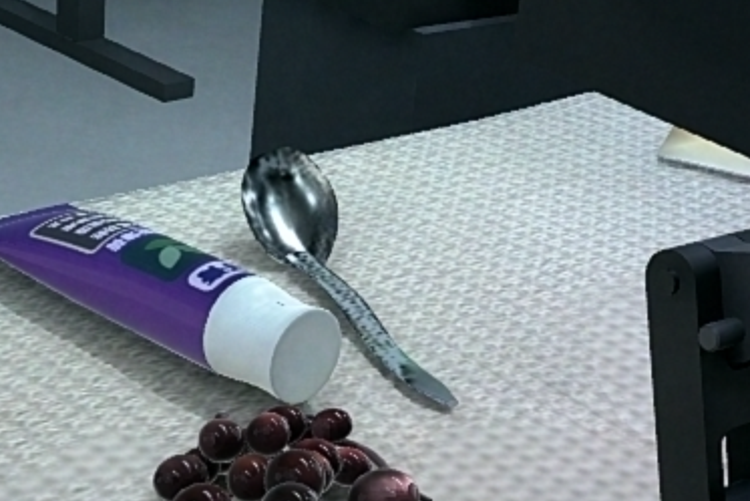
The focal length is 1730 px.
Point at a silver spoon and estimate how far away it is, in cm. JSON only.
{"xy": [292, 206], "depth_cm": 65.4}
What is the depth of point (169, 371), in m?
0.561
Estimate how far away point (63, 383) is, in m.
0.546
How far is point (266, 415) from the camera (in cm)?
48.7
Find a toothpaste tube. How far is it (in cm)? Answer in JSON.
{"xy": [77, 248], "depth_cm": 57.5}
